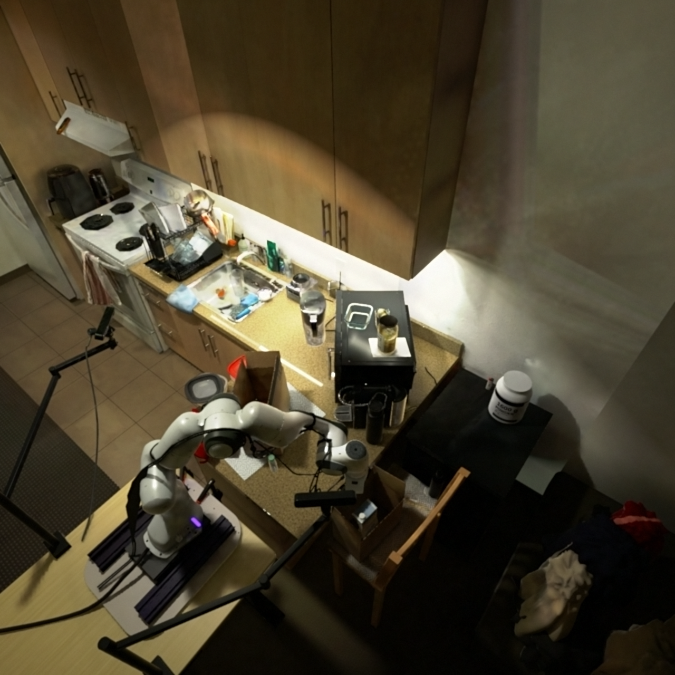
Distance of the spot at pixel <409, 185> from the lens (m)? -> Approx. 1.62 m.
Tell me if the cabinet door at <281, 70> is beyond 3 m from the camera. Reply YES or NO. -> NO.
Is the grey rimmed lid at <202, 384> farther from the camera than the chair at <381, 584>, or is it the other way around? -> The grey rimmed lid.
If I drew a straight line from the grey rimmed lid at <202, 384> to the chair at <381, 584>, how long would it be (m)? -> Approx. 1.18 m.
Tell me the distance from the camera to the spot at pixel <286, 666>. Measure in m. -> Approx. 2.15 m.
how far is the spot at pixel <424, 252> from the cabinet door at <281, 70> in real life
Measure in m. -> Approx. 0.89 m.
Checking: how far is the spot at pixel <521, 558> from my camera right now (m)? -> Approx. 2.05 m.
